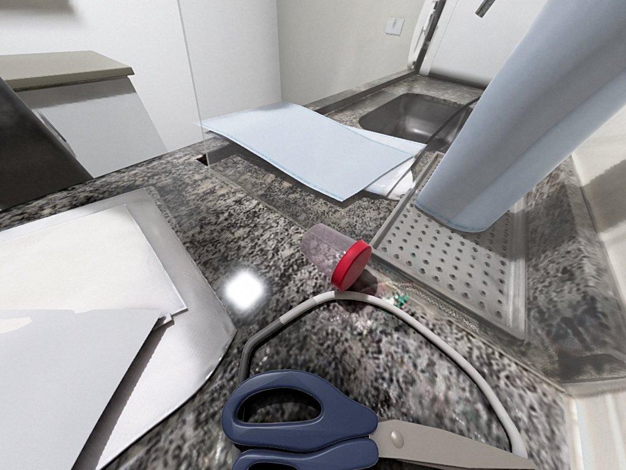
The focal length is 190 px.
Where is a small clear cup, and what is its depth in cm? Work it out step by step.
Location: (322, 242)
Endpoints: (313, 263), (335, 230)
Size in pixels = sqrt((335 - 313)^2 + (263 - 230)^2) = 40 px
Physical size: about 4.1 cm
Distance from the camera = focal length * physical size / size in pixels = 190 * 4.1 / 40 = 19.5 cm
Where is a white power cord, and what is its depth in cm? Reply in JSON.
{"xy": [515, 444], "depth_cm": 12.9}
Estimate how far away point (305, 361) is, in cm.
15.9
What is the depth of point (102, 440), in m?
0.121
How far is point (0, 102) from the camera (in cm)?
30.4
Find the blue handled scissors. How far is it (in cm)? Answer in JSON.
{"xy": [397, 440], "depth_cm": 12.0}
